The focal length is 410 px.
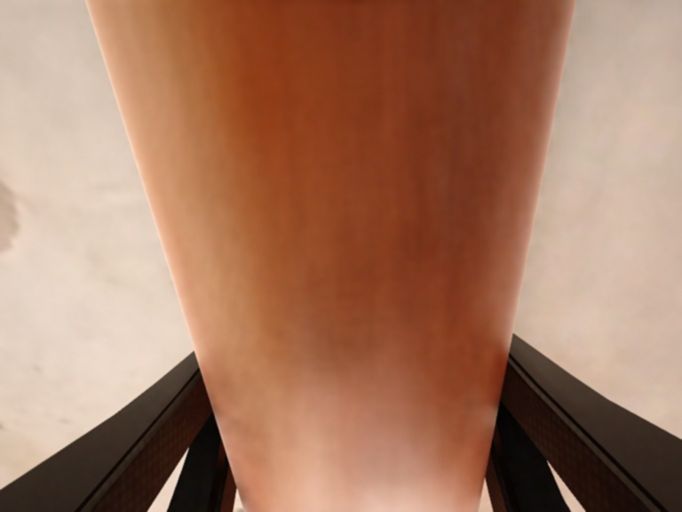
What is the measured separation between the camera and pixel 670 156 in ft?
0.373

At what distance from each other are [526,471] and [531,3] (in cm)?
7.9

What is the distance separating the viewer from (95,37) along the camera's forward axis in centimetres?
10.9

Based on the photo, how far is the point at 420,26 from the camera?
0.030 metres

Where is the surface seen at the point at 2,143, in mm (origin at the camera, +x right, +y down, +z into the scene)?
(-103, -34, 124)

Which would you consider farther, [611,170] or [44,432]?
[44,432]

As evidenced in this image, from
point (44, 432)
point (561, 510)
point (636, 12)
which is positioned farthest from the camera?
point (44, 432)

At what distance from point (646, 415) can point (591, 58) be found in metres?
0.138

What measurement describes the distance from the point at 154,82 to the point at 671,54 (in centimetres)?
12.5

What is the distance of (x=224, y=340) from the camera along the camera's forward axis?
0.165ft

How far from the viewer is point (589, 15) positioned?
0.099 metres

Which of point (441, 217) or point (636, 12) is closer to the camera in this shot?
point (441, 217)

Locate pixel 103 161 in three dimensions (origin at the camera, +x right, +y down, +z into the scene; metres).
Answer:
(-0.073, -0.029, 0.125)

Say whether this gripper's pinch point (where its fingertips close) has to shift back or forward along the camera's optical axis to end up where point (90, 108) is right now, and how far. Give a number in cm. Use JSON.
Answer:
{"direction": "forward", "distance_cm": 2.2}

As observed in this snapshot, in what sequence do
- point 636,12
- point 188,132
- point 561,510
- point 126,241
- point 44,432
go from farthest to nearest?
point 44,432 > point 126,241 > point 636,12 > point 561,510 > point 188,132

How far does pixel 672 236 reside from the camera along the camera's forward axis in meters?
0.125

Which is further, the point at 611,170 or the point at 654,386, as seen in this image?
the point at 654,386

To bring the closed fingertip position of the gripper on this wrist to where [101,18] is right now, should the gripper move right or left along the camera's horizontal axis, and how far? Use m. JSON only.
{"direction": "left", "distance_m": 0.025}

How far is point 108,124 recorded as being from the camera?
0.120 metres

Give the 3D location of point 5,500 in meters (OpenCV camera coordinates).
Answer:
(-0.038, 0.028, 0.046)

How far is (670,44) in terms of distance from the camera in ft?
0.332

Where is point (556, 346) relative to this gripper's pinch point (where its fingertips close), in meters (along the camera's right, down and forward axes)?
(0.075, 0.011, 0.051)

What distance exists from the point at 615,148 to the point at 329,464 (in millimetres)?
114

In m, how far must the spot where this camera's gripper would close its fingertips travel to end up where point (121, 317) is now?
0.103

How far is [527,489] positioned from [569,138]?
0.089 m

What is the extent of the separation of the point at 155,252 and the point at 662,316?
174 mm

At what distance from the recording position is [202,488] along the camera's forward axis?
79 mm
